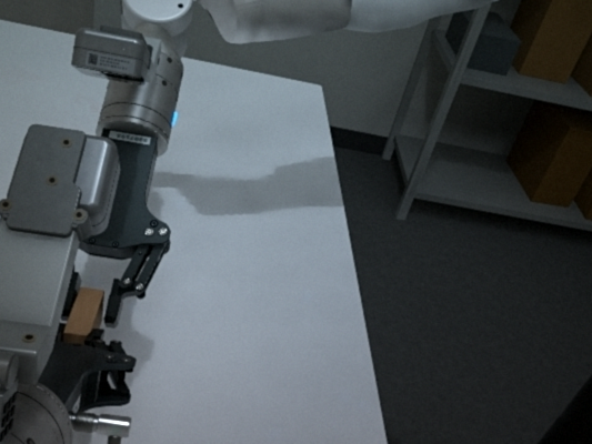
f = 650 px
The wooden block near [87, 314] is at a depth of 43.6 cm.
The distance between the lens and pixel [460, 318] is 186.1 cm.
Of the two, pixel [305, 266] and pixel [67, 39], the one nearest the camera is pixel [305, 266].
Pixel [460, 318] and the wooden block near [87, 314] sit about 156.5 cm from each other.
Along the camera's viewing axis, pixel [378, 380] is 159.9 cm out.
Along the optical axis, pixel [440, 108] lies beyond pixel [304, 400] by 141.1 cm.
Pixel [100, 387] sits 37.6 cm from the camera.
